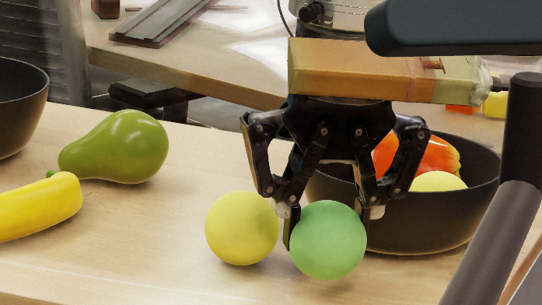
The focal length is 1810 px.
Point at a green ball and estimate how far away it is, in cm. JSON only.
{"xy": [328, 224], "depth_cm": 133.0}
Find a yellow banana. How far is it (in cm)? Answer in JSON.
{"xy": [21, 205], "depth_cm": 142.5}
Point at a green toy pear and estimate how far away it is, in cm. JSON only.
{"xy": [139, 138], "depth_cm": 154.8}
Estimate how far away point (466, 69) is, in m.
1.238
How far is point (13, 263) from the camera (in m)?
1.396
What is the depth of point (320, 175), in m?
1.432
